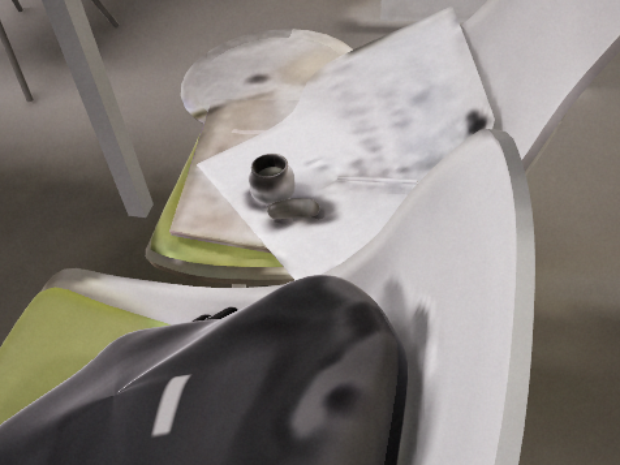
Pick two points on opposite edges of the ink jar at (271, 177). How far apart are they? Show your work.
Real span: about 6.1 cm
Endpoints: (248, 184), (292, 171)
Apparent span = sqrt((292 - 248)^2 + (184 - 171)^2) = 46 px
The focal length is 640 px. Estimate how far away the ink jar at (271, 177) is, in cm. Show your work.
Distance from the camera = focal length * real span / apparent span = 640 * 6.1 / 46 = 84.9 cm
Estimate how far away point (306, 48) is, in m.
1.118
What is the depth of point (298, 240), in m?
0.799
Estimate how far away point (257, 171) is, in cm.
85.9
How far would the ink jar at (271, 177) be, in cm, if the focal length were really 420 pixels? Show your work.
Distance from the camera = focal length * real span / apparent span = 420 * 6.1 / 46 = 55.7 cm
